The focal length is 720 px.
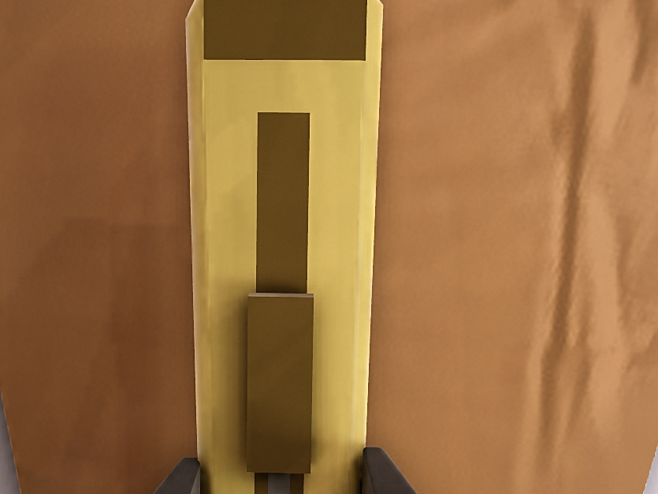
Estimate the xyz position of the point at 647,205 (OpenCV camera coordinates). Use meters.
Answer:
(0.058, -0.007, 0.138)

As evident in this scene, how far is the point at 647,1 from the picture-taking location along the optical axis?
0.443 feet

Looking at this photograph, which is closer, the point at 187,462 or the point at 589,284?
the point at 187,462

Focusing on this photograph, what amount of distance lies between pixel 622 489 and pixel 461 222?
60 millimetres

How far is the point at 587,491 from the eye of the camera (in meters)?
0.14

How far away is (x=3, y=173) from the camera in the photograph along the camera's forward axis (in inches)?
5.07

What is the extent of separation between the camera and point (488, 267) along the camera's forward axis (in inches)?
5.38

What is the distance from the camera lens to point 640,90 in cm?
13.6

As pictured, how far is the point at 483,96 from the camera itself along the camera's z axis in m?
0.13

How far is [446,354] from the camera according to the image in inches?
5.41

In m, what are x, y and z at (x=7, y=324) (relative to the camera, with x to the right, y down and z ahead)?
(-0.060, 0.015, 0.131)

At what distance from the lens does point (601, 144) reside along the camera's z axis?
13.7 centimetres

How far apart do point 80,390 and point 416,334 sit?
6.4 cm

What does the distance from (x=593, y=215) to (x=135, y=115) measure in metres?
0.09

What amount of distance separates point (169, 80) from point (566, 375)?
0.301 feet

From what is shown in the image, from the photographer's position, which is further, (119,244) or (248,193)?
(119,244)
